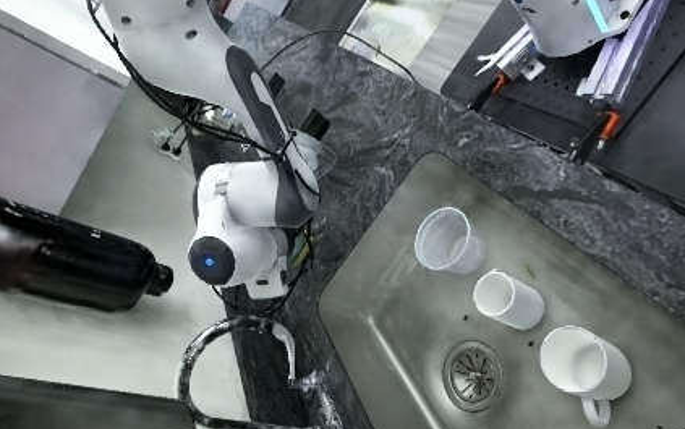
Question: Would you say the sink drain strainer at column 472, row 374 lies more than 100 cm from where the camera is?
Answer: No.

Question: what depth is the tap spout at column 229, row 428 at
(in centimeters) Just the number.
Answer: 57.9

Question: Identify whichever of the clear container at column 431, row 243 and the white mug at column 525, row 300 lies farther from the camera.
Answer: clear container

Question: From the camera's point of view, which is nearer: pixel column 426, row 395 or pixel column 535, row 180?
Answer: pixel column 535, row 180

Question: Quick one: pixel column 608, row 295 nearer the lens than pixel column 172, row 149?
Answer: Yes.

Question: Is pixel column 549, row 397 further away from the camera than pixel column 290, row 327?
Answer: No.

